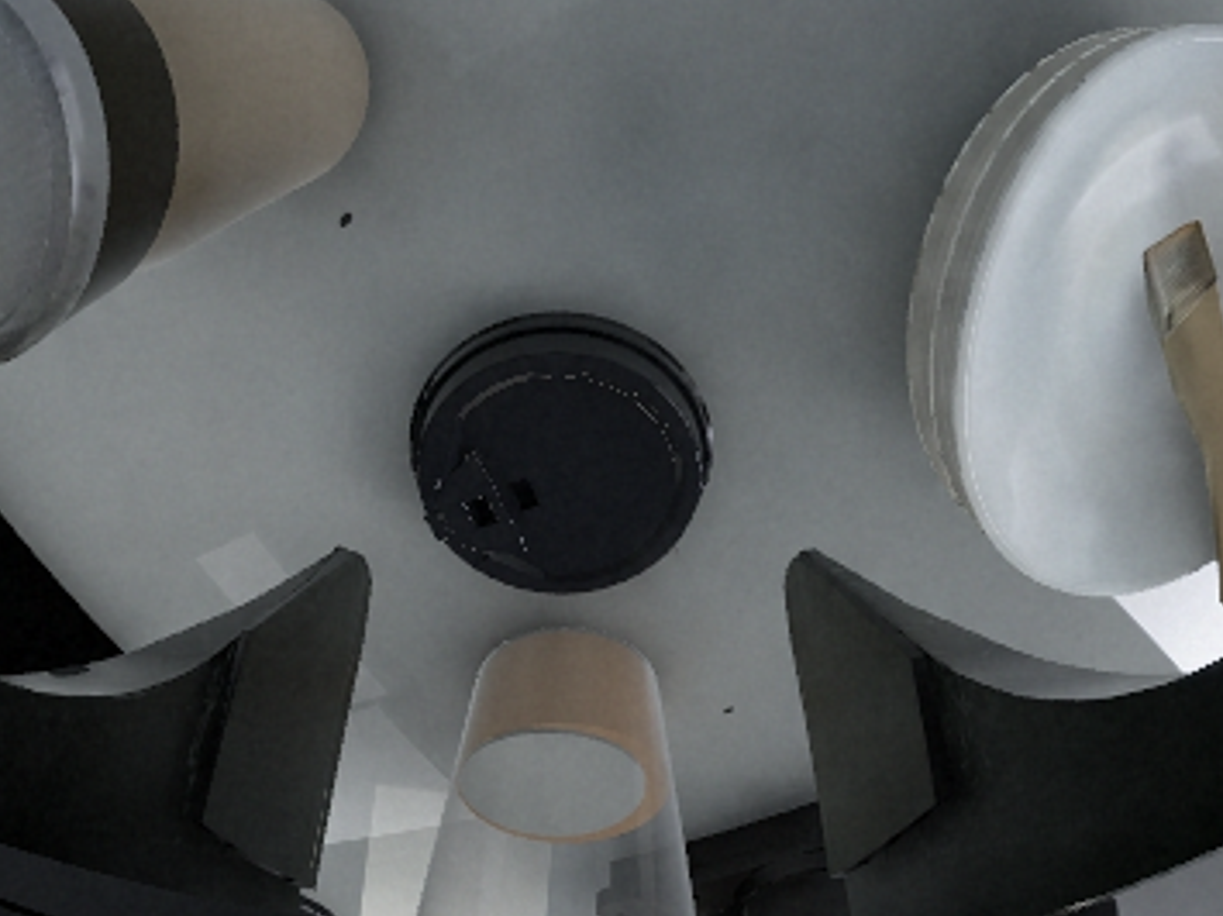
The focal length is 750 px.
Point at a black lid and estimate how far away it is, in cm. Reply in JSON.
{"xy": [546, 466], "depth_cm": 20.9}
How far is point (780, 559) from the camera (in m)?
0.24
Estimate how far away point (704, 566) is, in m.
0.24
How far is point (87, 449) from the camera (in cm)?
23.6
